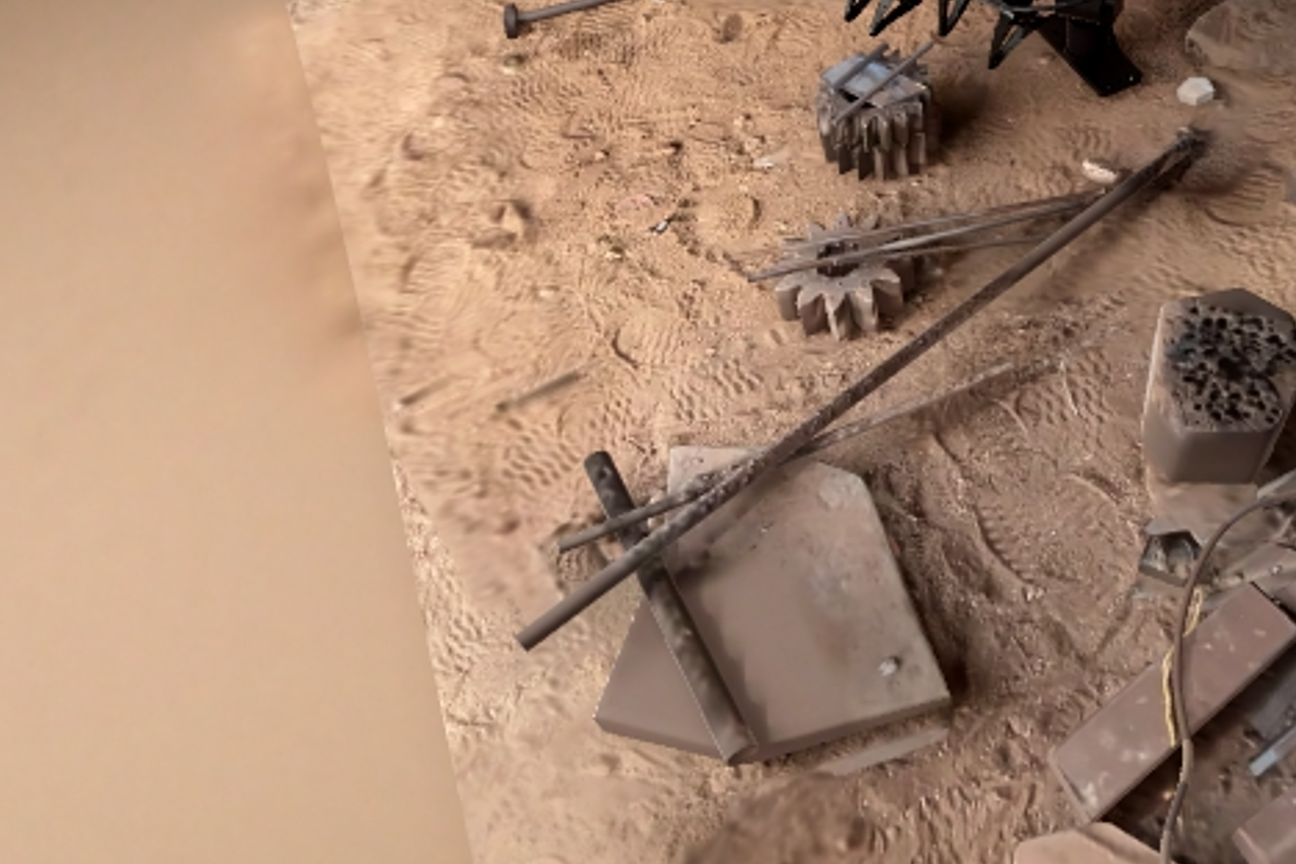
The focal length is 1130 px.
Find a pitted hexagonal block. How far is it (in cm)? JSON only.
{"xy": [1211, 416], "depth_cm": 116.2}
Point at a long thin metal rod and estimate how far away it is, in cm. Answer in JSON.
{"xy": [1128, 186], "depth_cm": 150.1}
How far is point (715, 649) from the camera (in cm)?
121.4
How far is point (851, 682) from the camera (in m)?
1.16
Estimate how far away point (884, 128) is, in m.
1.58
